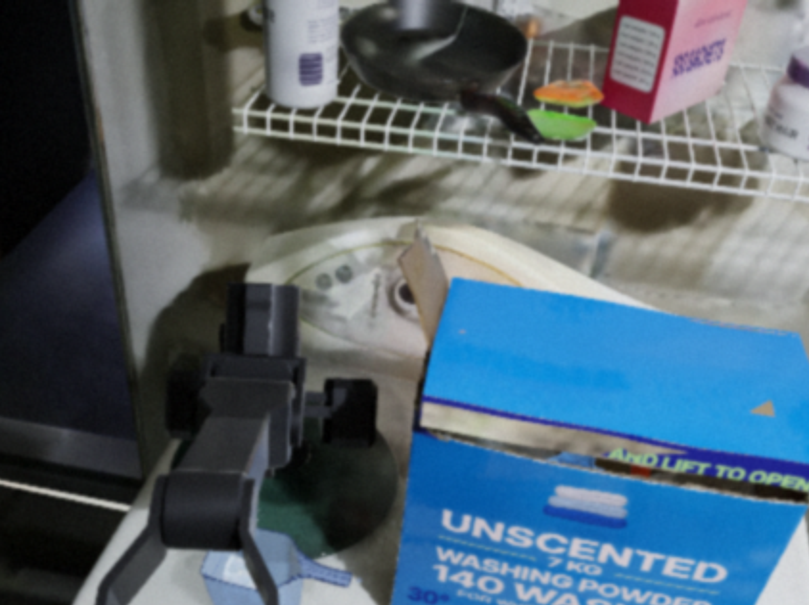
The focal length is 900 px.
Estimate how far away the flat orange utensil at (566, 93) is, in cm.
96.6
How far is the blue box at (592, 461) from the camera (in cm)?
63.0
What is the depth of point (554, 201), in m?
1.278
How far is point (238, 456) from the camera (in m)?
0.485
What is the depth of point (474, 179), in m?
1.283
